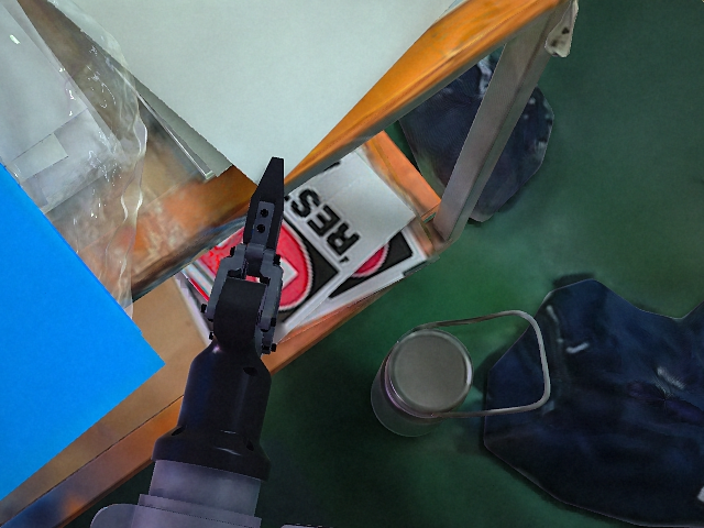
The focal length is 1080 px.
[request] How much more remote from the camera is the danger sign located at <388, 268> than the spot at <230, 142>? (Unit: metres) Just the number.
[reply] 0.64
[request] Is the spot at <285, 207> more remote from the camera than the spot at <31, 447>?
[reply] Yes
[request] Please tell me the depth of the spot at <220, 19> as seen from the camera. (Unit: metres) Just the number.
[reply] 0.70
[request] Taking depth into account, what's the distance between the danger sign located at <388, 268> and the spot at <230, 142>? (Unit: metres) Just the number.
[reply] 0.66
[request] What's the depth to the spot at <539, 139>? (Unit: metres) Just the number.
[reply] 1.51
